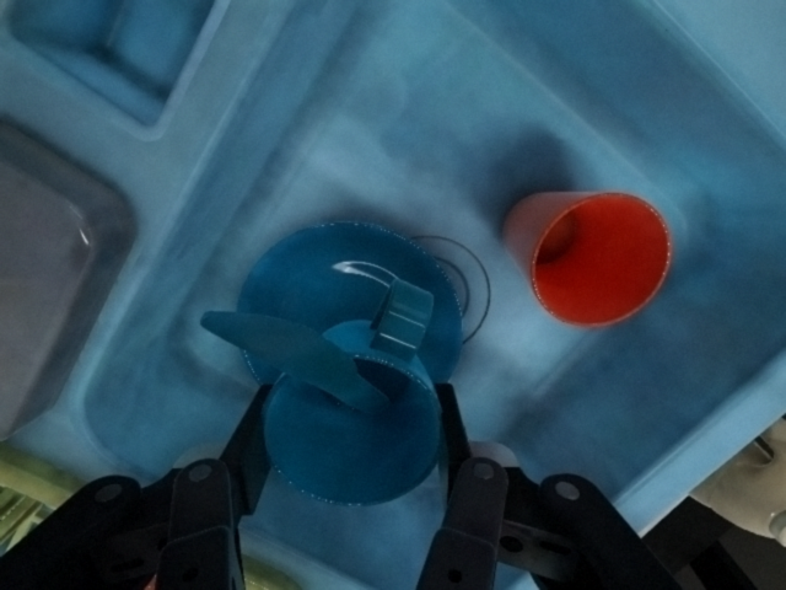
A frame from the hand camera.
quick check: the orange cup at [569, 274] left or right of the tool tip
right
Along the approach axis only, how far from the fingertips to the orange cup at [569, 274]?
2.5 centimeters
